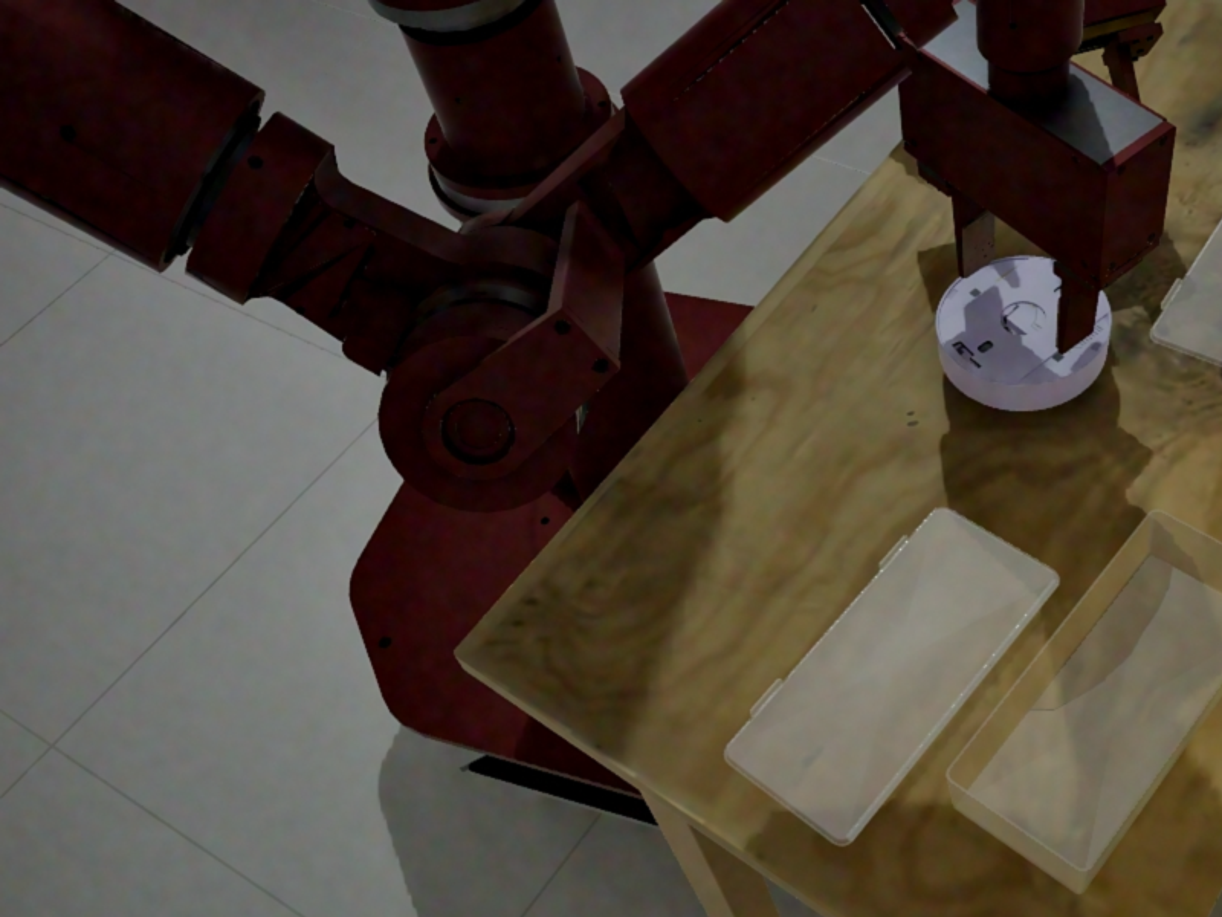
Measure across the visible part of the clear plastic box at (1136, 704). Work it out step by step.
True span ≈ 7.8 cm
Opposite edges: (1047, 641), (1189, 741)
Span in pixels = √((1189 − 1047)² + (741 − 641)²) = 174 px
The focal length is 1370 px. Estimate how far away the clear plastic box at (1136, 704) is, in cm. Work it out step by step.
Depth = focal length × true span / span in pixels = 1370 × 7.8 / 174 = 61.4 cm
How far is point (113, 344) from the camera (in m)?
1.929
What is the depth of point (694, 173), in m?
0.512
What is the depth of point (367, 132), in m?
2.130
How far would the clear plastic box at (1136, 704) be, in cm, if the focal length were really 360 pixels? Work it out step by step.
Depth = focal length × true span / span in pixels = 360 × 7.8 / 174 = 16.1 cm
